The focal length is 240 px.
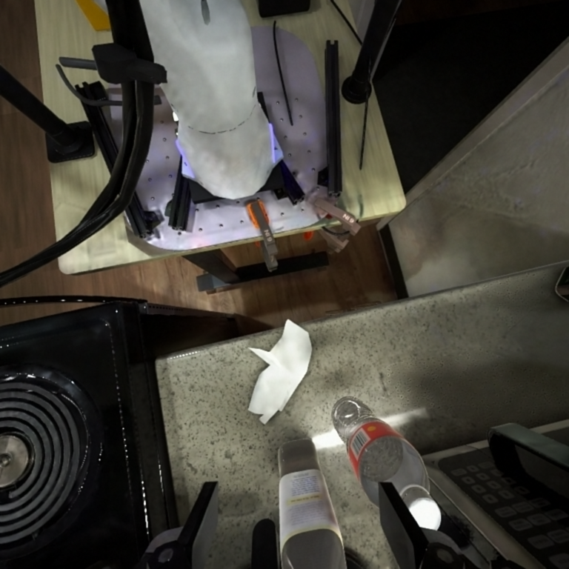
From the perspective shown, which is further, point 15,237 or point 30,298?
point 15,237

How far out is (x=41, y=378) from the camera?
0.332 meters

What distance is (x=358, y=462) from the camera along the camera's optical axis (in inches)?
9.35

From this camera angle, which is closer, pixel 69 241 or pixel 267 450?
pixel 69 241

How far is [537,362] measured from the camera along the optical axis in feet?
1.318

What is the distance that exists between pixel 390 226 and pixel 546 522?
117.4 centimetres

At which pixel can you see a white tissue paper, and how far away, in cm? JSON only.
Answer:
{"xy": [275, 393], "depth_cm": 36.5}

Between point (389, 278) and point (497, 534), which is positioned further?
point (389, 278)

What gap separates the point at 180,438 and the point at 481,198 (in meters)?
0.959

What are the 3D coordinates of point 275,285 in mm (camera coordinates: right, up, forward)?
(-50, -6, 1274)

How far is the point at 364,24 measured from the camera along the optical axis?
1.125m

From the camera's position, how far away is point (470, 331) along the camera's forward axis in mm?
406

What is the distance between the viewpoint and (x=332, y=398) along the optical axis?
0.383 meters

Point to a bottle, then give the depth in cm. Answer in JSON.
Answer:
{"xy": [307, 508], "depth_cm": 23.5}

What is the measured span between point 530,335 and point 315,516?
455 millimetres

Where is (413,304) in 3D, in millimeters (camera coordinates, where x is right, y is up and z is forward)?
(224, -35, 409)

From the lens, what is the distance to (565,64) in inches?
18.32

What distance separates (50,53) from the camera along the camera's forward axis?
50.2 cm

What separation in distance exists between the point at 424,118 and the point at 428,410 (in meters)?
1.732
